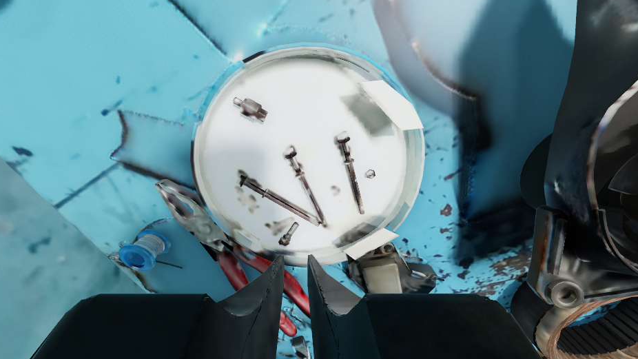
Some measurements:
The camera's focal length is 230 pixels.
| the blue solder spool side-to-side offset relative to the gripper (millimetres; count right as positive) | -131 |
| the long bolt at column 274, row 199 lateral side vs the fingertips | left |
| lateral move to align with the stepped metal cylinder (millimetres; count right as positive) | -33 |
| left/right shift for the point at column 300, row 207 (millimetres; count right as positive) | 3 |
